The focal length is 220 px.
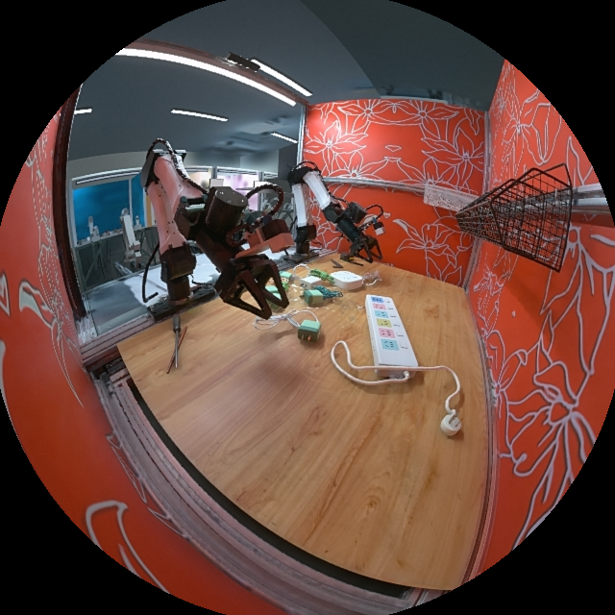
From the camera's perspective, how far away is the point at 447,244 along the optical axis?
0.890 m

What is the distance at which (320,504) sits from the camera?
0.173 metres

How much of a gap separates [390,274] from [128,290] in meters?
1.075

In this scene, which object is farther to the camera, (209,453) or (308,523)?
(209,453)

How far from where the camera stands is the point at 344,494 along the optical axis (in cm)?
18.4

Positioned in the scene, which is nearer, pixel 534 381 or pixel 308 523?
pixel 308 523

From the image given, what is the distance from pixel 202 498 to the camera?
0.565 ft

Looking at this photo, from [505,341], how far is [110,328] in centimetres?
98.4

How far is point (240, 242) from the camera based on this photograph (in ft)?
1.107

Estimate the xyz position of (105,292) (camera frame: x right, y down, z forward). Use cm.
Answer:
(-77.9, -5.7, 58.8)

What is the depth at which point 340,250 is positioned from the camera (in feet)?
4.014

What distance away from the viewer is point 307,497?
18.1 centimetres

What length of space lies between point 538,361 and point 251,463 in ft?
1.488

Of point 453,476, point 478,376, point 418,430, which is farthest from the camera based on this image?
point 478,376

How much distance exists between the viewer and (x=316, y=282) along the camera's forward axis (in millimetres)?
692

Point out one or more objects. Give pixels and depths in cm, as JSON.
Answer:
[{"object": "white power strip", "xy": [385, 349], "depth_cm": 39.1}, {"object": "green plug", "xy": [313, 332], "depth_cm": 43.5}, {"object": "white power socket", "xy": [346, 282], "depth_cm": 69.6}, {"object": "black wire basket", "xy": [497, 225], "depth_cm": 19.0}]

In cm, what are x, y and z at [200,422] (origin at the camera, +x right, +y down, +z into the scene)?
(-15.2, 16.2, 25.5)

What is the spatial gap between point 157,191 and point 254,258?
0.352 m
